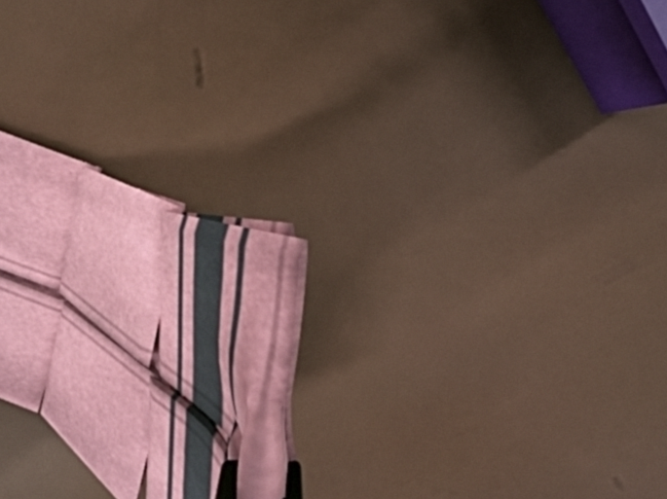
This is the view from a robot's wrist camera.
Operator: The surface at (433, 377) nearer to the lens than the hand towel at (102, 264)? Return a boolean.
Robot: False
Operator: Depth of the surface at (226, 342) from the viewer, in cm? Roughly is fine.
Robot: 12
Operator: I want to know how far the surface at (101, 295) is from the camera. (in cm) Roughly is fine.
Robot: 17
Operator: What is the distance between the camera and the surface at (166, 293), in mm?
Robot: 151
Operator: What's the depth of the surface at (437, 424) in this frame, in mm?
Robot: 260
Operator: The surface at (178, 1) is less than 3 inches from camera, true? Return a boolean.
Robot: False
